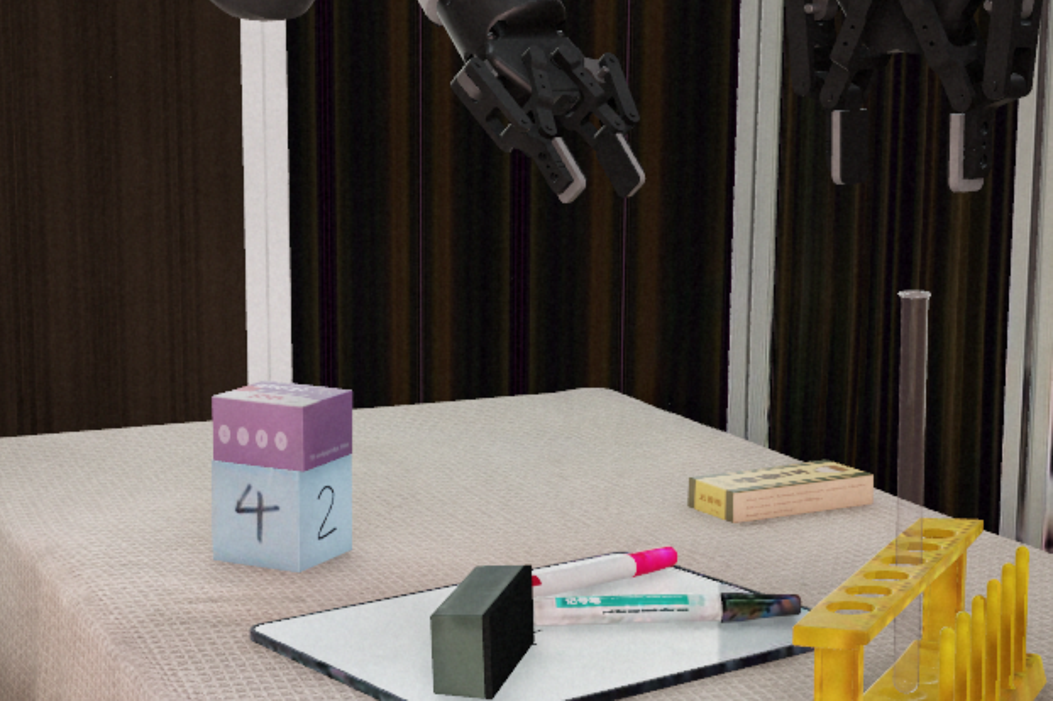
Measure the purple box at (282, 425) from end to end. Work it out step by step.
True size ≈ 9.5 cm
Endpoints: (213, 418), (351, 433)
Size in the image = sqrt((351 - 213)^2 + (433 - 418)^2) = 139 px
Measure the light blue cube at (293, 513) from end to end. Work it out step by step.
True size ≈ 9.6 cm
Endpoints: (212, 513), (351, 513)
Size in the image = 351 - 212 = 139 px
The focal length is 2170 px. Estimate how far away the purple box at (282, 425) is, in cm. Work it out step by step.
Depth = focal length * true size / size in the image = 2170 * 9.5 / 139 = 148.3 cm
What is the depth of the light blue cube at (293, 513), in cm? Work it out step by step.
Depth = focal length * true size / size in the image = 2170 * 9.6 / 139 = 149.9 cm
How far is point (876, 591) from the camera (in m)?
1.072
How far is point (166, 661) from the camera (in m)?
1.247
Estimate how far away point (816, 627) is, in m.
1.008
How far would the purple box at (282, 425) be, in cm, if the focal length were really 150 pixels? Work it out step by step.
Depth = focal length * true size / size in the image = 150 * 9.5 / 139 = 10.3 cm
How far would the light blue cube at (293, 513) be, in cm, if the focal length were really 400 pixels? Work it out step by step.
Depth = focal length * true size / size in the image = 400 * 9.6 / 139 = 27.6 cm
